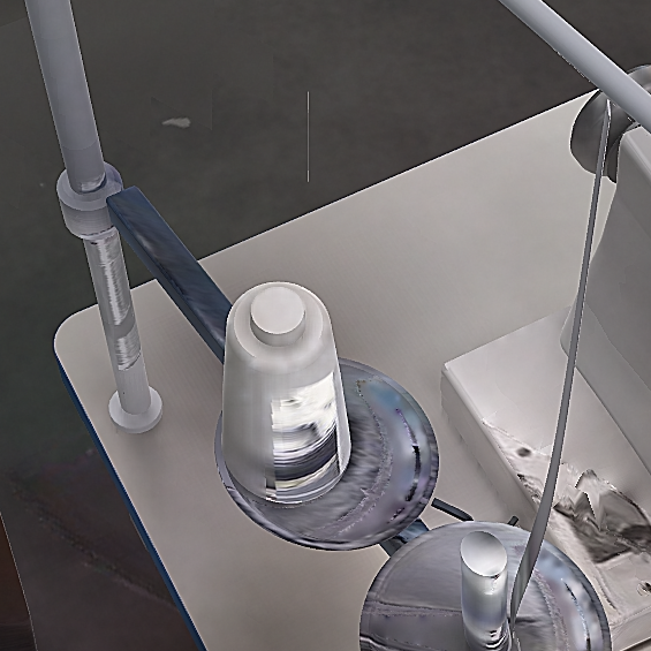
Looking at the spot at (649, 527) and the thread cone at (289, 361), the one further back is the spot at (649, 527).
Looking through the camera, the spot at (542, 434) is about one hundred twelve centimetres away.
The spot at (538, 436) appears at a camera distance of one hundred twelve centimetres.
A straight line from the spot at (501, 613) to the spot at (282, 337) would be sixteen centimetres long.
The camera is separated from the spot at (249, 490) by eighty-three centimetres.
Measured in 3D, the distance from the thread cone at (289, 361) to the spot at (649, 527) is forty-three centimetres.
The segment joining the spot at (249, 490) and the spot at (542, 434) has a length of thirty-five centimetres.
